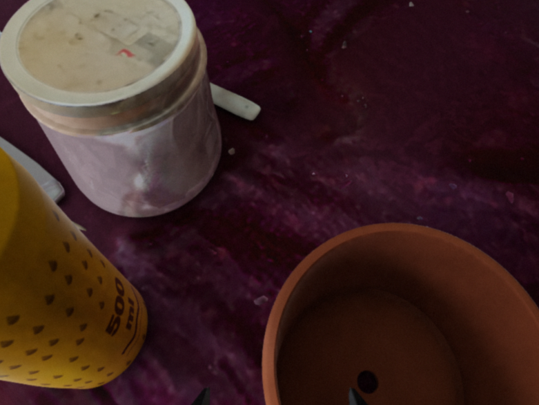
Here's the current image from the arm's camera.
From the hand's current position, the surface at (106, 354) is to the left.
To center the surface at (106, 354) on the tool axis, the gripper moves 0.08 m to the left and 0.02 m down.
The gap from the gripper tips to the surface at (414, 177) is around 0.21 m.
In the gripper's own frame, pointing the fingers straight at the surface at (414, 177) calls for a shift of 0.10 m to the right and 0.04 m up.
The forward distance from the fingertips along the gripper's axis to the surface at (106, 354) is 0.06 m.
